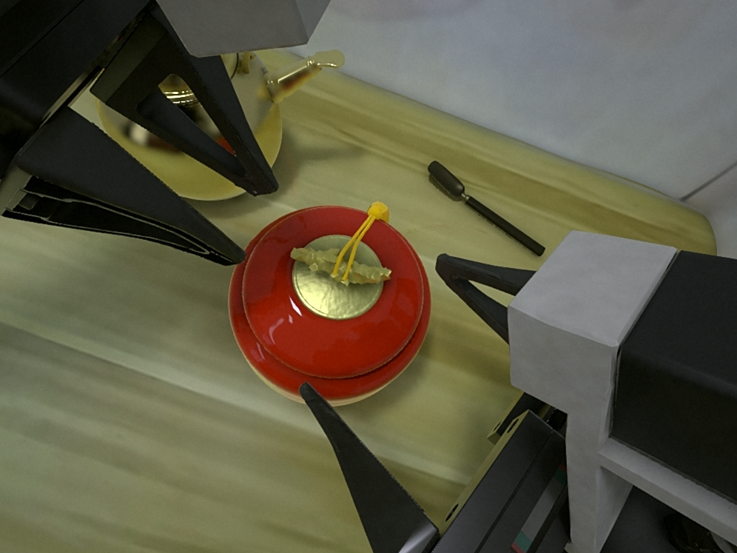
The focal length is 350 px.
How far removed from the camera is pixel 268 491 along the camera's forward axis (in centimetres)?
24.6

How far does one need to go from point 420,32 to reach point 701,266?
362mm

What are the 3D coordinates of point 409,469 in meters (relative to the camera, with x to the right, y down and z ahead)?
(0.031, 0.146, 0.265)

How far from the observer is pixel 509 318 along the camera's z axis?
72 mm

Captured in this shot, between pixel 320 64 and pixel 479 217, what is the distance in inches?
8.03

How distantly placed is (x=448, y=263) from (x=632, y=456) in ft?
0.401

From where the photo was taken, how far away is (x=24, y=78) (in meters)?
0.081

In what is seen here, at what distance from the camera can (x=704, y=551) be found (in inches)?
3.47

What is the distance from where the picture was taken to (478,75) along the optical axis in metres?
0.357

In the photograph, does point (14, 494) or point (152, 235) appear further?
point (14, 494)

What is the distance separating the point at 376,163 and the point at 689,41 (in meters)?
0.275

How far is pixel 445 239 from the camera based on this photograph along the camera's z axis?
34.3cm

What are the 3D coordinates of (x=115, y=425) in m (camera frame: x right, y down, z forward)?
(-0.175, 0.103, 0.246)

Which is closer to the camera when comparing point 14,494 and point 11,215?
point 11,215

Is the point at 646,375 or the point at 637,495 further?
the point at 637,495

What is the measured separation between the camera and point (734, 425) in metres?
0.049

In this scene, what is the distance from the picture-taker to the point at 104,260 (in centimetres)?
28.5

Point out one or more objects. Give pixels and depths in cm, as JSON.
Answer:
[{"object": "black tea scoop", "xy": [433, 167], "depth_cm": 35.8}, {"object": "red tea caddy lid", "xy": [349, 321], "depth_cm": 18.0}]
